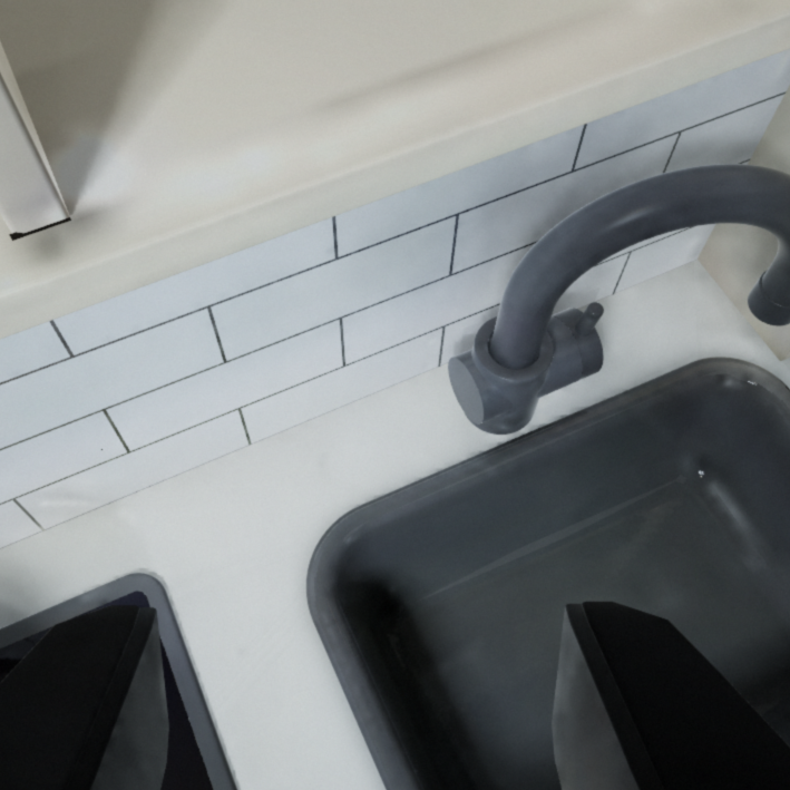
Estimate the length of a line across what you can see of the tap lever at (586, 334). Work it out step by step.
True span ≈ 2.9 cm
Edges: (576, 308), (601, 368)
Apparent span = √((601 - 576)² + (368 - 308)²) = 65 px
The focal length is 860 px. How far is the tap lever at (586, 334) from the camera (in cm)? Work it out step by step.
Depth = focal length · true span / apparent span = 860 · 2.9 / 65 = 38.4 cm
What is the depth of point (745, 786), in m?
0.079
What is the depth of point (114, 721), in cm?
8.8
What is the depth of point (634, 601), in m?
0.424
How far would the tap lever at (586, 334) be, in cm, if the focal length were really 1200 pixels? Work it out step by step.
Depth = focal length · true span / apparent span = 1200 · 2.9 / 65 = 53.5 cm
